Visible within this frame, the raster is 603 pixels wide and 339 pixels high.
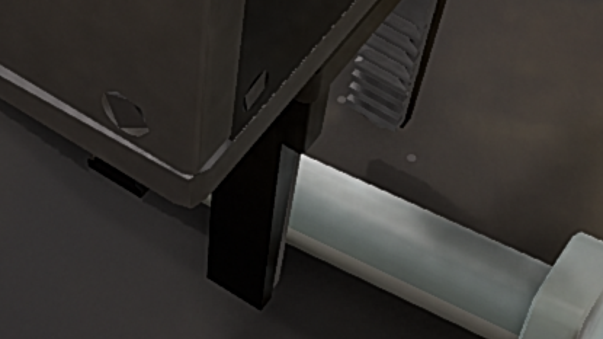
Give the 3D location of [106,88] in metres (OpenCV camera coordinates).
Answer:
(-0.019, -0.008, 0.132)

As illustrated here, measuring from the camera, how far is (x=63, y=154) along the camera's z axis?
0.990ft

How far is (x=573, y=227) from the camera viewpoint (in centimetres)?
29.2

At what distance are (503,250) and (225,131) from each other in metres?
0.13

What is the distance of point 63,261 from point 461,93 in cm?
9.8

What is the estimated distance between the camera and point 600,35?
327 mm

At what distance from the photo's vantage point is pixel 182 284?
0.921 feet

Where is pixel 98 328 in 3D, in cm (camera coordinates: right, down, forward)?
(-4.0, 3.1, 27.4)

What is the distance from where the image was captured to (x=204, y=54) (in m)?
0.12

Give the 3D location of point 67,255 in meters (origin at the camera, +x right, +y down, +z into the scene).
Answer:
(-0.048, 0.018, 0.285)

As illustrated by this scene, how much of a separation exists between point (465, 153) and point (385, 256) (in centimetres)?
5.0

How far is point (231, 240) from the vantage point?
0.24 m

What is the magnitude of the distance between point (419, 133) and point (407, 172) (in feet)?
0.04

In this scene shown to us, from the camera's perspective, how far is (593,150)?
30.5cm

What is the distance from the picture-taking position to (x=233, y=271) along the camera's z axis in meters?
0.25

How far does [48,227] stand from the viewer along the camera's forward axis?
0.29 meters
